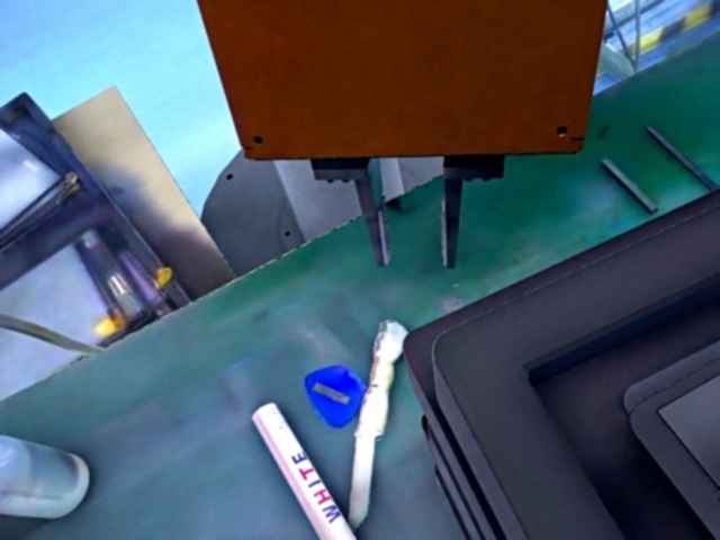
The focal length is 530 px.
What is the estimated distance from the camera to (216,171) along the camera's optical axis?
1455 millimetres

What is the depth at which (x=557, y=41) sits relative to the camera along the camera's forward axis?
7.88 inches

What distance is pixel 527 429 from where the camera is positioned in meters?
0.115

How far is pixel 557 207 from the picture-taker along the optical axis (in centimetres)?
37.4

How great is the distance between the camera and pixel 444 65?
0.214 meters

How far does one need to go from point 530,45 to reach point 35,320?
1.883ft

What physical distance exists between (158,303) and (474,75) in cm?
45.1

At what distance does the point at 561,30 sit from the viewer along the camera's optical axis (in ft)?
0.648

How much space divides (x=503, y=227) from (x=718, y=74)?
0.213 metres

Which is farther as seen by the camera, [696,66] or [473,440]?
[696,66]

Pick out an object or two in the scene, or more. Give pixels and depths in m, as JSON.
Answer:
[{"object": "thin curved hose", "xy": [33, 329], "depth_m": 0.334}, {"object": "white marker", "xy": [316, 495], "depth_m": 0.293}, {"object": "flat panel", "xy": [126, 257], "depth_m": 0.601}, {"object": "gray rectangular rod", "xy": [618, 177], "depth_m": 0.372}, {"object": "grey metal stick", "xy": [696, 173], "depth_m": 0.367}, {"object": "blue plastic pick", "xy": [331, 415], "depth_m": 0.327}]

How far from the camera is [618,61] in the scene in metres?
1.270

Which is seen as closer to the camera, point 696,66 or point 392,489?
point 392,489

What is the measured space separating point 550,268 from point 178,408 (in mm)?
265

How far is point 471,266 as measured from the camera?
0.363m

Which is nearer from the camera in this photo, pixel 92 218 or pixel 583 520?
pixel 583 520

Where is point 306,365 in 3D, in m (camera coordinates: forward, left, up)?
(0.347, 0.035, -0.062)

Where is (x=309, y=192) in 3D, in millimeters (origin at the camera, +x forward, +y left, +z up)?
(703, 66, 101)
